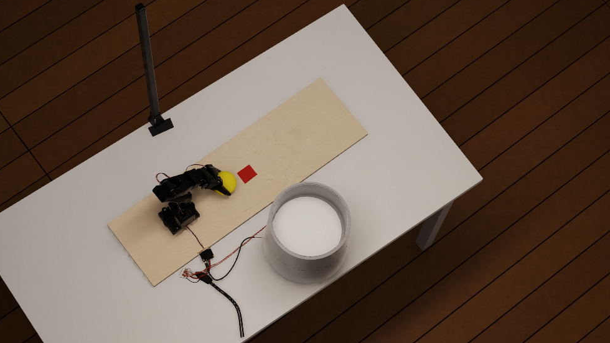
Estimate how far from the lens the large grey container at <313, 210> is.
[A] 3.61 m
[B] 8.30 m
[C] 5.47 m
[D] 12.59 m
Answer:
[A] 3.61 m
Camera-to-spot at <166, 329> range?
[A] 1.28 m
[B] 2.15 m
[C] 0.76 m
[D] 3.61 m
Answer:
[D] 3.61 m
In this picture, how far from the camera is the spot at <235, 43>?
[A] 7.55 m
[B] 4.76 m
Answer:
[B] 4.76 m
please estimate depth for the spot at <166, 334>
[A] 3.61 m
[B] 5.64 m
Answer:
[A] 3.61 m
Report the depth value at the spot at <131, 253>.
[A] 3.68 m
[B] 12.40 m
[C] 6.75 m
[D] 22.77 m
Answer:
[A] 3.68 m
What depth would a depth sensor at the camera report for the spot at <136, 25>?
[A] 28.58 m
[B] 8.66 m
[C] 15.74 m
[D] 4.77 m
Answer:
[D] 4.77 m
